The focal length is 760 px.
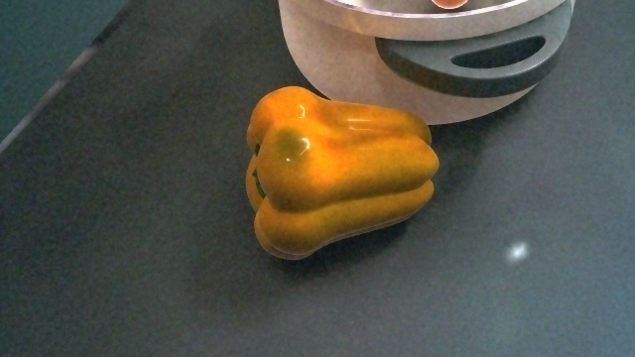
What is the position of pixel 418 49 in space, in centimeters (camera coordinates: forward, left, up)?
(23.0, -3.1, 3.9)

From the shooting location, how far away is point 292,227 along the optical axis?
0.21 m

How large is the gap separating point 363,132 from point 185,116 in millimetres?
92

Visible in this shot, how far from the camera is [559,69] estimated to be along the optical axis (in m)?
0.29

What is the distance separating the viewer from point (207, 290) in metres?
0.24

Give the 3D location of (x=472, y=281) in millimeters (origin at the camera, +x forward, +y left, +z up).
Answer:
(232, -47, -31)

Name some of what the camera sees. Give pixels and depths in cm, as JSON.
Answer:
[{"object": "toy bell pepper", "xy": [323, 160], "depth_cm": 21.1}]

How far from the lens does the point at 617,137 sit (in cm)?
26.5

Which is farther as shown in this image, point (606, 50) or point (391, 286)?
point (606, 50)

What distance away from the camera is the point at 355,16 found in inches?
9.08

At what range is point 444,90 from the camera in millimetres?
227

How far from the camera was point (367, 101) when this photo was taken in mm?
262

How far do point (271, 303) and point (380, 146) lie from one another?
5.9 cm

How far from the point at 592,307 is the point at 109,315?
0.14m

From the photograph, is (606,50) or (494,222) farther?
(606,50)

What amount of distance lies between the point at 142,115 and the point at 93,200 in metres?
0.04

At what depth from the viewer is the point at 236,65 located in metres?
0.31

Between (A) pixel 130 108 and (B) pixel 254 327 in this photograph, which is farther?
(A) pixel 130 108
